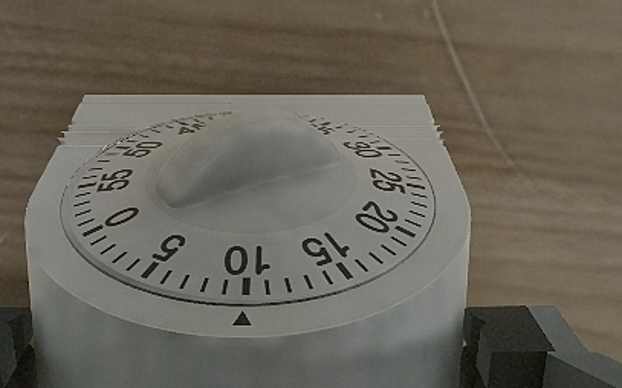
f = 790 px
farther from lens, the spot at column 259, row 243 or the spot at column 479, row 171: spot at column 479, row 171
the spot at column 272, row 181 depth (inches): 5.3
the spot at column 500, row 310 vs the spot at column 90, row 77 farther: spot at column 90, row 77
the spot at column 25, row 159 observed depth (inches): 8.9
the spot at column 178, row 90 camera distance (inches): 8.8
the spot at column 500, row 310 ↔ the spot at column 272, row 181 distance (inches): 1.7
